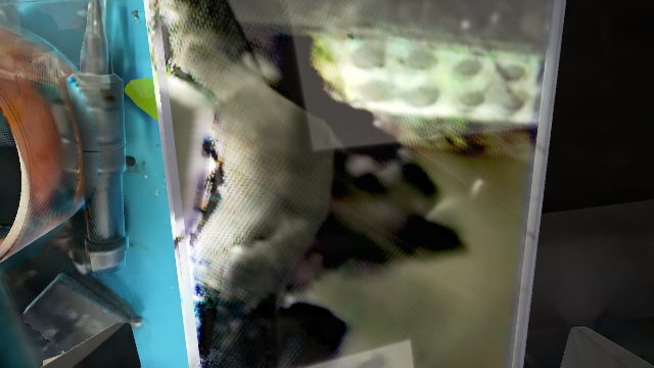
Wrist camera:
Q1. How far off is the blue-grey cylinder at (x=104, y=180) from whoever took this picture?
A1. around 18.0 centimeters

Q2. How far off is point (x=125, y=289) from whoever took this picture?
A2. around 20.9 centimeters

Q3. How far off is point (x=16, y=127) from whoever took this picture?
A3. around 14.3 centimeters

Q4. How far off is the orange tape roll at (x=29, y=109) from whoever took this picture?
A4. around 14.8 centimeters

